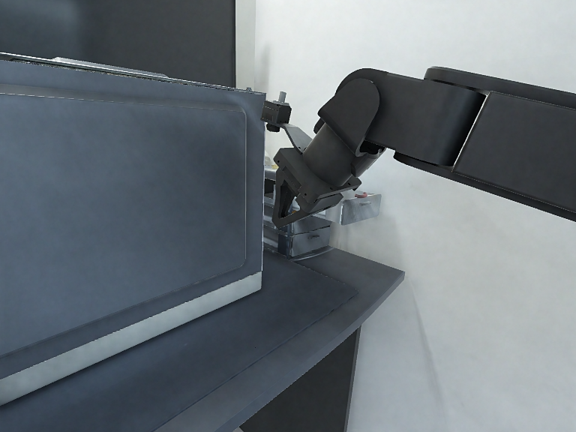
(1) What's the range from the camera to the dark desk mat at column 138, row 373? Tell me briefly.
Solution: I'd estimate 30.5 centimetres.
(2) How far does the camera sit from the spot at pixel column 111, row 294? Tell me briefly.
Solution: I'd say 30.1 centimetres.
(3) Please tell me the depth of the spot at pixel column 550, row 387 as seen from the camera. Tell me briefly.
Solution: I'd estimate 46.5 centimetres.
